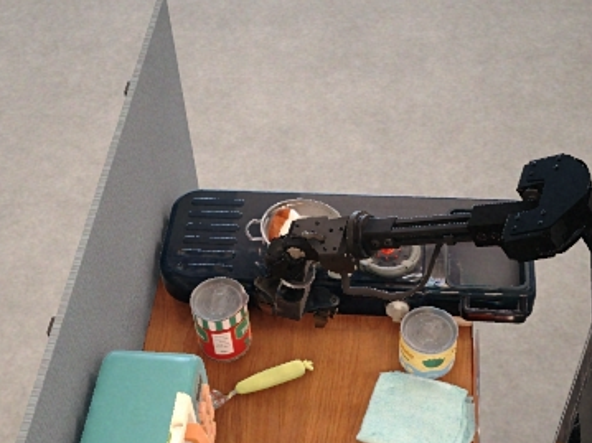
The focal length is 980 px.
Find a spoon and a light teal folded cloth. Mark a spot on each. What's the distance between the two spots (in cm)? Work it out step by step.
Spoon: pixel (294, 368), depth ≈ 116.5 cm
Light teal folded cloth: pixel (442, 427), depth ≈ 110.9 cm
Offset in the image plane ≈ 17.8 cm
Depth offset = 116.5 - 110.9 = 5.6 cm
Total distance = √(offset in the image plane² + depth offset²) = √(17.8² + 5.6²) = 18.7 cm
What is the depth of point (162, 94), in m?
1.268
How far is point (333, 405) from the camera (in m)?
1.147
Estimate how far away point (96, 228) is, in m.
1.024
